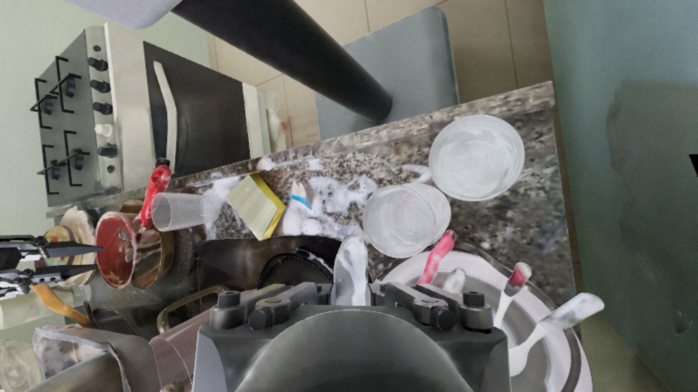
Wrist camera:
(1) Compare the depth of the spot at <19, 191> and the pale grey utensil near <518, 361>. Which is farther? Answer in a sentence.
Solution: Measured from the camera, the farther of the spot at <19, 191> and the pale grey utensil near <518, 361> is the spot at <19, 191>.
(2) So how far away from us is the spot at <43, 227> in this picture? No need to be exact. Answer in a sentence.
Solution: The range from the camera to the spot at <43, 227> is 107 centimetres.
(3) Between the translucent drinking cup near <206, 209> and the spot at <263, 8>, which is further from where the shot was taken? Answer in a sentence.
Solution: Checking the spot at <263, 8> against the translucent drinking cup near <206, 209>, the farther from the camera turns out to be the translucent drinking cup near <206, 209>.
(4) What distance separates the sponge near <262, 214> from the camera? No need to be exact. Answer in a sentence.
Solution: In camera coordinates, the sponge near <262, 214> has a depth of 43 centimetres.
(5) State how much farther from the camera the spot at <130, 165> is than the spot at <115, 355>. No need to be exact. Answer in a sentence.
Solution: Compared with the spot at <115, 355>, the spot at <130, 165> is farther from the lens by 43 centimetres.
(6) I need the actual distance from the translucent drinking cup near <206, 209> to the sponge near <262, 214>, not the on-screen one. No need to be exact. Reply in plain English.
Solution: Straight-line distance, the translucent drinking cup near <206, 209> to the sponge near <262, 214>: 14 centimetres.
